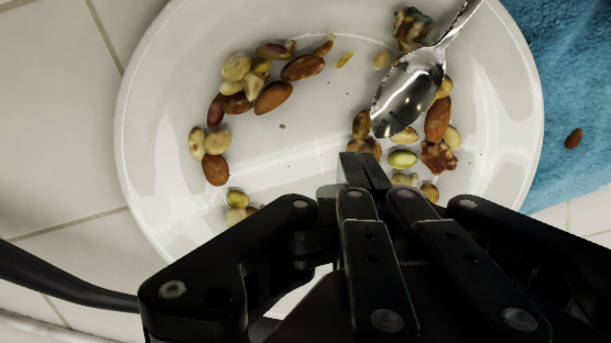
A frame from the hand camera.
Please determine how far apart the almond at column 303, row 67 and the black serving spoon at column 44, row 274 are. In m, please. Answer in JSON. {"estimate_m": 0.168}
How far does the almond at column 303, row 67 lie from the point of view of this shot? In m, please. Answer in JSON. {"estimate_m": 0.188}
Can you tell how far the black serving spoon at column 44, row 274 is from the camera? In m, please. Answer in JSON. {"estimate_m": 0.202}
How far from the camera would you say the tan nut at column 210, row 141 is? In m, please. Answer in JSON. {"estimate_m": 0.200}
